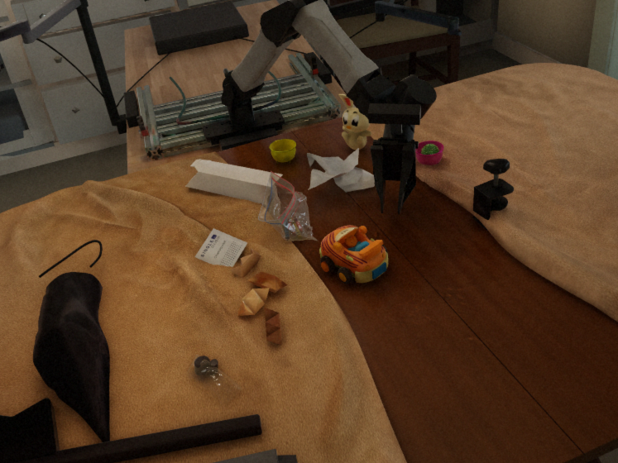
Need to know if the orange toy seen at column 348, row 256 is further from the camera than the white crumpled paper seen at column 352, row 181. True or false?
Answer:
false
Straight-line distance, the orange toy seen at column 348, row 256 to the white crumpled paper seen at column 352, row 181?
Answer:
0.31 metres
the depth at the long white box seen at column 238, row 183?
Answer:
1.36 metres
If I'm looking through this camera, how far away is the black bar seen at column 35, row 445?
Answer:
0.88 metres
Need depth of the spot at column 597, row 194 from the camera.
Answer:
1.25 metres
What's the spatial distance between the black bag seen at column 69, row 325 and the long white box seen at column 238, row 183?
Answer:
0.48 metres
